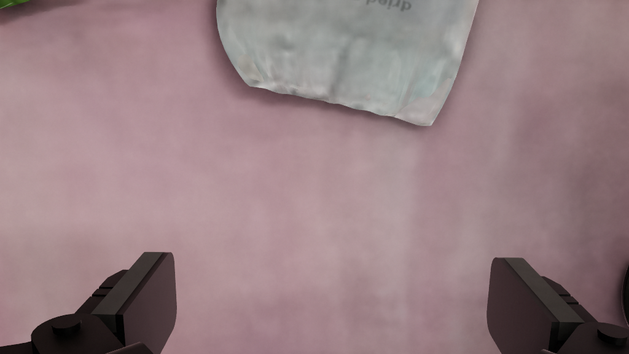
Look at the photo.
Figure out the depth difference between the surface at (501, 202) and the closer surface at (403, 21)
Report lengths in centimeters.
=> 4.1
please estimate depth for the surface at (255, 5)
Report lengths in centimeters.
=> 19.3
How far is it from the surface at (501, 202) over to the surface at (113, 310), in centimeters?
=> 18.0
